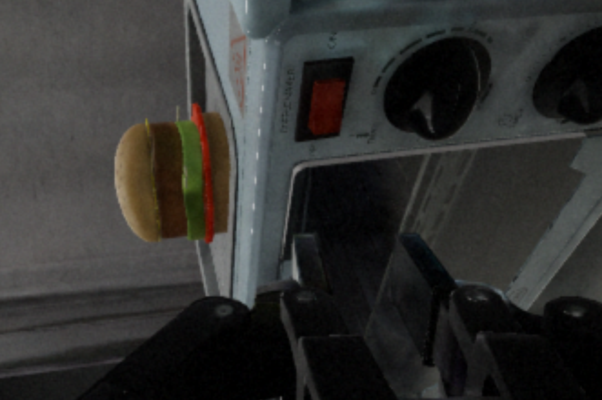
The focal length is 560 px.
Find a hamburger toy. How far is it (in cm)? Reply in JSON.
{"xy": [173, 195], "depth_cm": 29.3}
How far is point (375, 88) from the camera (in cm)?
18.0
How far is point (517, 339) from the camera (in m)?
0.100
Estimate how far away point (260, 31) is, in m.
0.159
